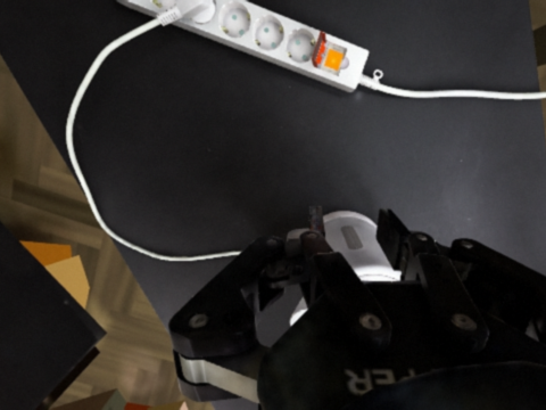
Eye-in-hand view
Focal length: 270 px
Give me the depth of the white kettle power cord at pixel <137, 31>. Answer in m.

0.33

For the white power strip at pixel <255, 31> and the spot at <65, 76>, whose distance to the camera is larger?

spot at <65, 76>

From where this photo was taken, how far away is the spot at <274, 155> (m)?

0.41

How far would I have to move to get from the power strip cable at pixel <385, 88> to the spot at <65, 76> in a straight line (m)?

0.44

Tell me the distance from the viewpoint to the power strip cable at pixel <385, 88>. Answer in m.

0.35

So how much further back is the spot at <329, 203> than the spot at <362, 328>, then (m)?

0.36

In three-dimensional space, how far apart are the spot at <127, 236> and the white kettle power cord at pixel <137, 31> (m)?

0.30

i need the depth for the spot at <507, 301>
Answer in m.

0.10

